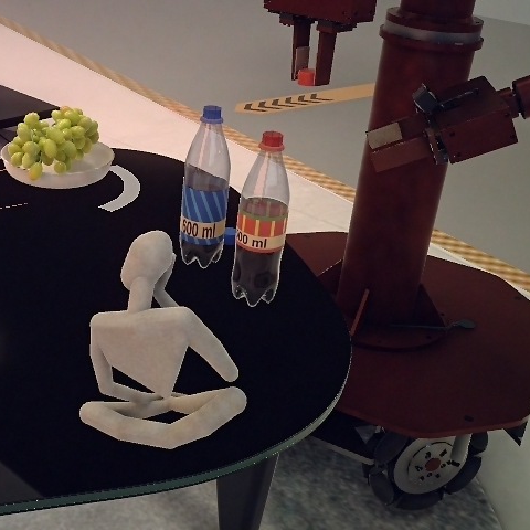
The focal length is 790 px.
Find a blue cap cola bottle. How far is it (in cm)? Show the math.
Location: (194, 233)
Endpoints: (199, 263), (212, 104)
Size in pixels = √((212 − 199)² + (263 − 104)²) = 160 px
True size ≈ 22.2 cm
Distance from the camera = focal length × true size ÷ size in pixels = 790 × 22.2 ÷ 160 = 109.6 cm
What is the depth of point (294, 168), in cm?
262.3
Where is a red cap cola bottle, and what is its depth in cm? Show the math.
Location: (260, 241)
Endpoints: (253, 306), (272, 130)
Size in pixels = √((272 − 253)² + (306 − 130)²) = 177 px
True size ≈ 23.1 cm
Distance from the camera = focal length × true size ÷ size in pixels = 790 × 23.1 ÷ 177 = 103.1 cm
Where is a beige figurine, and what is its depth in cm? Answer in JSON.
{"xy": [150, 331], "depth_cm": 67.8}
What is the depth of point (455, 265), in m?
1.529
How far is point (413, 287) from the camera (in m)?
1.271
